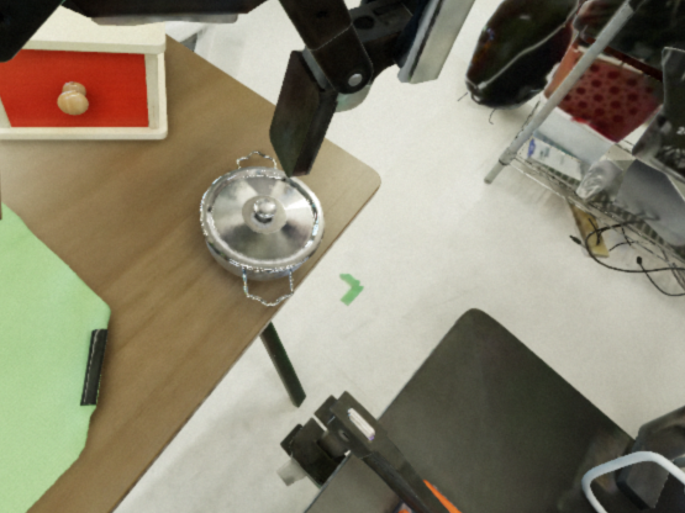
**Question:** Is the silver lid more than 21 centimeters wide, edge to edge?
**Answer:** Nope

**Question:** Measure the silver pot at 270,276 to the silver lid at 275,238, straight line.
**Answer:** Approximately 3.0 centimeters

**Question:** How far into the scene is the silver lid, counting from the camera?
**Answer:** Approximately 37.8 centimeters

